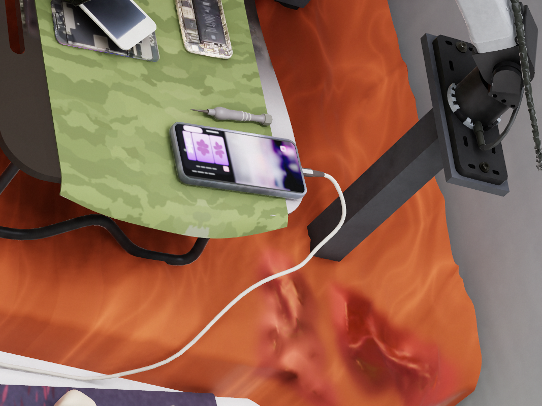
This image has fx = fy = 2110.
**Is the white charging cable at pixel column 309, row 257 less than 1 metre out from the lens? (yes/no)**
no

**How much distance separates the camera from the grey precision screwdriver at pixel column 216, row 114, in m? Leave out the unit.**
2.47

**What's the depth to the charging phone at pixel column 261, row 170, in m? Leave out the unit.**
2.46

**How much distance separates the camera from the open phone at pixel column 213, row 37, in m? Leave out the unit.**
2.55

**What is the distance between the camera and the surface at column 428, row 67, in m? Leave out the unit.**
2.53

**Find the distance between the surface at column 153, row 195 and the camera. Answer in m. Leave out the unit.**
2.37

